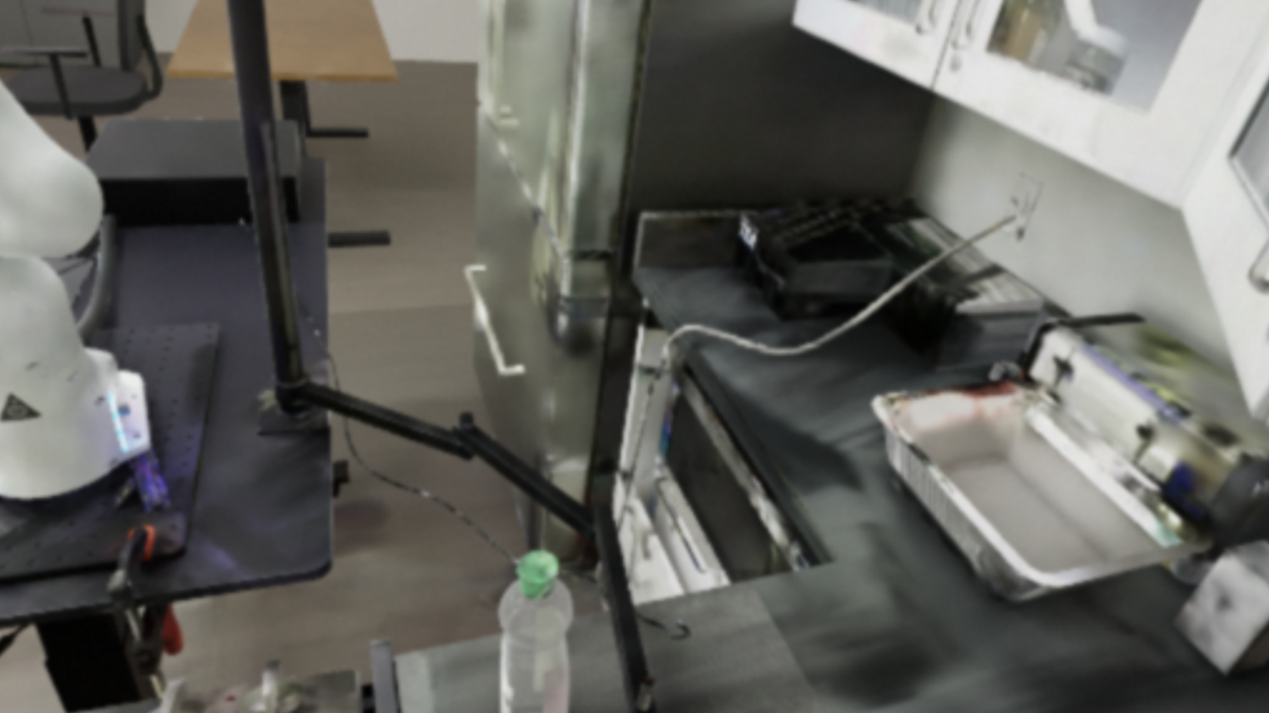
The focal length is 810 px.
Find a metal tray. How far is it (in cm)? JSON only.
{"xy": [1027, 514], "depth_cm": 105.7}
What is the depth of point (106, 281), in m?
1.263
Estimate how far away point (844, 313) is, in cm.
144.7
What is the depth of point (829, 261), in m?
1.368
